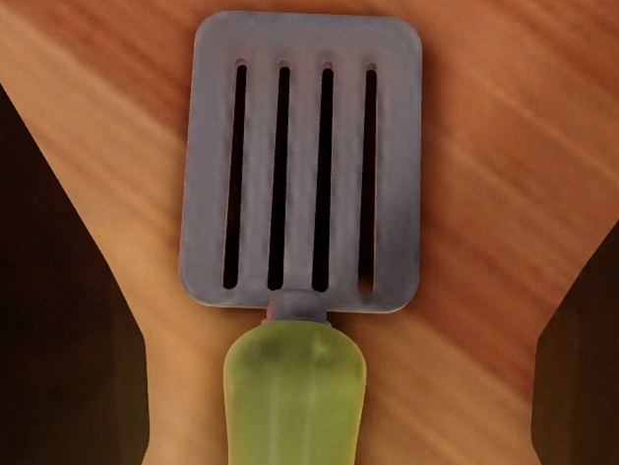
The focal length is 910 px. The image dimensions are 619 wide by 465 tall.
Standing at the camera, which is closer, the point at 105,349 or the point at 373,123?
the point at 105,349

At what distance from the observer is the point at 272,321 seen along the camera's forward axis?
0.387ft

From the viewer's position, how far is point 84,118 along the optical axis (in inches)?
5.30

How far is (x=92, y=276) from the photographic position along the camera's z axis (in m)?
0.07

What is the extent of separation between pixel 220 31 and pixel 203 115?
0.042 ft

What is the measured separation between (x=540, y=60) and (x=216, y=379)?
6.8 centimetres

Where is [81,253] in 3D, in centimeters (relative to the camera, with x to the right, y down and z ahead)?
(-1.7, 0.2, 7.0)

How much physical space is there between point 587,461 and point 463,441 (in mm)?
50

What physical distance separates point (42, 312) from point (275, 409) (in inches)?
2.02

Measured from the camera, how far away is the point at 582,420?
0.08m

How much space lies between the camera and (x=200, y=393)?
12.7cm

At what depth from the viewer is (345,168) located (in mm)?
125

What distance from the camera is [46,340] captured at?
0.205ft

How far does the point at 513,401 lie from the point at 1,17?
0.309 feet

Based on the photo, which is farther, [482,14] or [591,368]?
[482,14]

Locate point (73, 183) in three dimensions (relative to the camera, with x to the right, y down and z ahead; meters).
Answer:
(-0.034, -0.007, 0.133)

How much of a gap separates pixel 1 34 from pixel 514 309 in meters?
0.09

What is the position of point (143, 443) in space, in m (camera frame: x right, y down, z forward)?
(-0.017, 0.021, 0.093)

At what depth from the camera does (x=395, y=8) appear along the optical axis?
0.14 meters

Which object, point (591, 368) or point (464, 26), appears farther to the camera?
point (464, 26)

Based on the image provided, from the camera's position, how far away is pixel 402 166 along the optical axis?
0.12 m
